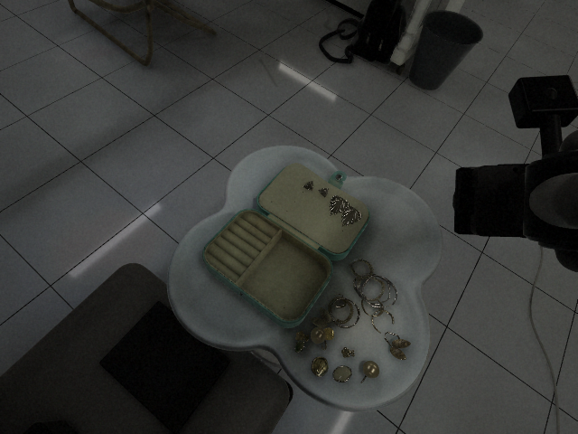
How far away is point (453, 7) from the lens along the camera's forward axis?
149.0 centimetres

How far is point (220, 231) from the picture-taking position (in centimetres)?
43.7

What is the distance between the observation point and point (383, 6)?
1.296 meters

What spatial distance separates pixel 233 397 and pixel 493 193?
55.7cm

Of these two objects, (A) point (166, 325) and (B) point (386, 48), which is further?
(B) point (386, 48)

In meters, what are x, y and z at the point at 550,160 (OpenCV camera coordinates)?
(0.152, -0.033, 0.185)

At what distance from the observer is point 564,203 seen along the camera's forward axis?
0.149 meters

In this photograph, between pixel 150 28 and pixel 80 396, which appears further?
pixel 150 28

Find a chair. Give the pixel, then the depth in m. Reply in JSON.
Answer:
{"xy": [147, 61], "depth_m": 1.280}

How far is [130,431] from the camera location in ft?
1.825

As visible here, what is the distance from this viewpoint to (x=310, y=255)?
450mm

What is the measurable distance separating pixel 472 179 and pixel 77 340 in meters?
0.723

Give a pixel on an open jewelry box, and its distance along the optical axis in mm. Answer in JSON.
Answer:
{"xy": [252, 239], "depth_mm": 438}

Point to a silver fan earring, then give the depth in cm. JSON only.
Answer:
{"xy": [339, 207], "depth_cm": 47.5}

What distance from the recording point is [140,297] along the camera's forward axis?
2.207 ft

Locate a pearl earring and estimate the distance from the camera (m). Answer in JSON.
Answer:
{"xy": [370, 372], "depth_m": 0.370}

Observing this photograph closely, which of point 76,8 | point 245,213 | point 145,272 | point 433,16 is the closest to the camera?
point 245,213

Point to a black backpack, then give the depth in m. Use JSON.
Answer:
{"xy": [376, 32], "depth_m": 1.373}

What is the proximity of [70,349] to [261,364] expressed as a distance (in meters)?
0.368

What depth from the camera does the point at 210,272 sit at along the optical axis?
1.389 feet

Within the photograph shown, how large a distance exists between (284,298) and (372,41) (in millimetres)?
1382

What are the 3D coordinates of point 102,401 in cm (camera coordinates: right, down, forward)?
(-33.7, 33.4, 57.4)

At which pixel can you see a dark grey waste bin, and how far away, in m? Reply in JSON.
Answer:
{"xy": [441, 52], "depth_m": 1.255}
